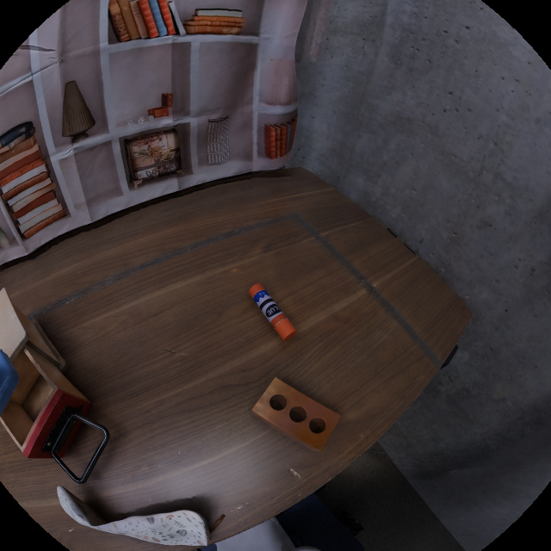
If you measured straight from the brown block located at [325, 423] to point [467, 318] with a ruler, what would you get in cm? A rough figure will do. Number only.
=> 44
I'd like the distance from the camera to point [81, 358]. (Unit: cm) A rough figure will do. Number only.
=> 28
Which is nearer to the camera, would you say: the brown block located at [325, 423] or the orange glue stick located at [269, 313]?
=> brown block
